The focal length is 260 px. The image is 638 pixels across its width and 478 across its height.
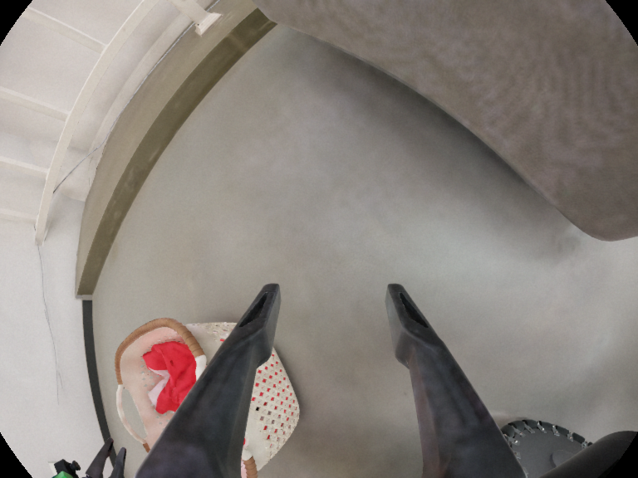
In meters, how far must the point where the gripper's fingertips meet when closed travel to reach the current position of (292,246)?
0.267

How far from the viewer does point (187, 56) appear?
1.563ft

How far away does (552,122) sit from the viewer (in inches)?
3.39

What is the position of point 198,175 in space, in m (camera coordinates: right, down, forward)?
(-0.243, -0.129, 0.471)

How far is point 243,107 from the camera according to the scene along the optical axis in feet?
1.458

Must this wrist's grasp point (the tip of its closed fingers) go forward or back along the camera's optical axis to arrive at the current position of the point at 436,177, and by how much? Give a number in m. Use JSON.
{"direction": "forward", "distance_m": 0.192}

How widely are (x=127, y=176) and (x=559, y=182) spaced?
0.805m

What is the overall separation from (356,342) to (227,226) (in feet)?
0.911

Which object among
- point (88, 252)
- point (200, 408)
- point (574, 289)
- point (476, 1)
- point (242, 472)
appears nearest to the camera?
point (200, 408)

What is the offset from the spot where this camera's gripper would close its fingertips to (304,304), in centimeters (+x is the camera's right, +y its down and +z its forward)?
(-2.6, 7.4, 24.5)

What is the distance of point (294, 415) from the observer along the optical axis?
290 mm

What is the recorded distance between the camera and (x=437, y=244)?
0.278 metres

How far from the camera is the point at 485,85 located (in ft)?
0.368

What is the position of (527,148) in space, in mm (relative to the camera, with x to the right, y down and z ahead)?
(136, -59, 121)

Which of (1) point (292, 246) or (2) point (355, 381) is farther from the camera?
(1) point (292, 246)

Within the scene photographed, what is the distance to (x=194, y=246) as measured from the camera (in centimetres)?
44.8

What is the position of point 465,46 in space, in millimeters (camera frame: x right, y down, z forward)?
(81, -107, 98)

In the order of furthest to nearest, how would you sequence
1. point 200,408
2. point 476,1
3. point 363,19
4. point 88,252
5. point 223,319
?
point 88,252, point 223,319, point 363,19, point 476,1, point 200,408

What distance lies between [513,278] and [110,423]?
1445 mm

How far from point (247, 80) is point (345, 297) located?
471 millimetres

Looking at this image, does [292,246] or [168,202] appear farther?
[168,202]

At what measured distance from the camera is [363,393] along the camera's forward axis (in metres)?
0.289

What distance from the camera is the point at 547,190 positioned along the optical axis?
0.434 feet

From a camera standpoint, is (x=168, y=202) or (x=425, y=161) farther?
(x=168, y=202)

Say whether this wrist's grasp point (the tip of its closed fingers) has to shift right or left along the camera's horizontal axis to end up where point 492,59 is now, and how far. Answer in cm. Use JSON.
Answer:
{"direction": "right", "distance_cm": 8.5}

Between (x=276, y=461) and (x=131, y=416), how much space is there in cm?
63.1

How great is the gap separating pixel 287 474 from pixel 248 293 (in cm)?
33.7
